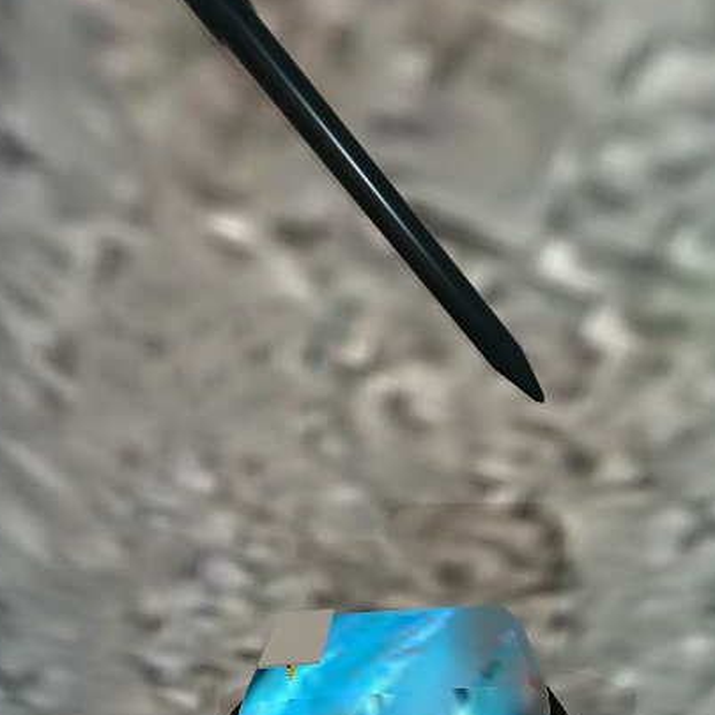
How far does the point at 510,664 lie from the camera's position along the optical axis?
0.061 m

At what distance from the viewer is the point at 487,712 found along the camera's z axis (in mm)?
56

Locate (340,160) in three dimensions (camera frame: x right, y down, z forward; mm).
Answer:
(1, -34, 81)

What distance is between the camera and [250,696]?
0.068 m

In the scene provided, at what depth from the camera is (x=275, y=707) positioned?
0.064 m

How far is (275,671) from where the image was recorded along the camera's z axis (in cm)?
7.1

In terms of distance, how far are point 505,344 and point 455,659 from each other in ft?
0.217

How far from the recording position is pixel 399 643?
2.84 inches

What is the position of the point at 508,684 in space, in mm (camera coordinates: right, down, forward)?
(30, 63, 58)

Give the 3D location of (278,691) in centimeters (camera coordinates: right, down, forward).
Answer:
(-1.3, 6.5, 6.6)

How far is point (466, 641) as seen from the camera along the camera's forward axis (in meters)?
0.069

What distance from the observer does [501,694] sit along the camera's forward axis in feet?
0.187

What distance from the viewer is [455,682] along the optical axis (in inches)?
2.38
